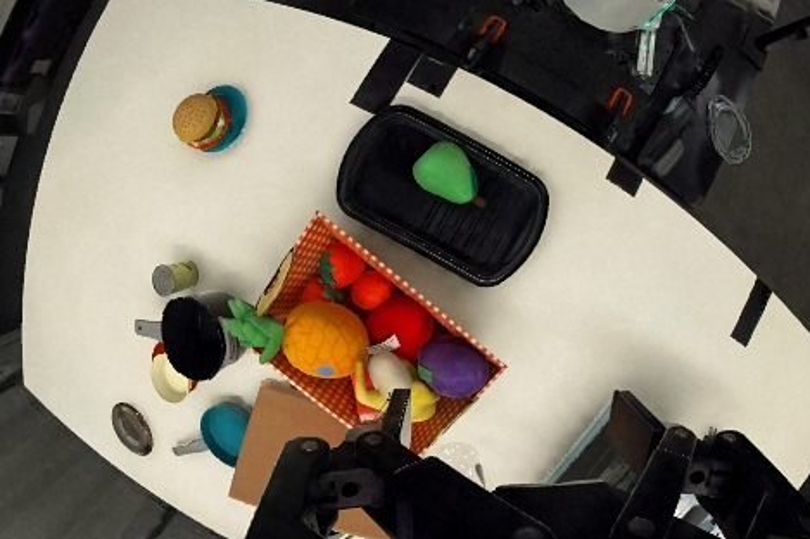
**Relative to the gripper, how far over to the left or right is the banana?**
left: 0.080 meters

**to get to the green plush pear, which way does the gripper go and how far on each axis**
left: 0.023 meters, up: 0.119 meters, forward: 0.286 meters

**Distance, please: fingertips to the pineapple plush at (323, 337).**
0.273 meters

**How far are the tips of the gripper jaws from the spot at (546, 296)?**
0.363 meters

**image from the wrist: is it up or down to get on the spot at (567, 427)**
down

**How far must I translate sideways so my jaws align with the spot at (451, 355)?**
left: 0.024 meters

**How deep is the banana relative to the fingertips, in the gripper's pointing direction?**
0.237 meters

**Along the approach direction, how far is the spot at (451, 355) past the fingertips?**
0.243 meters

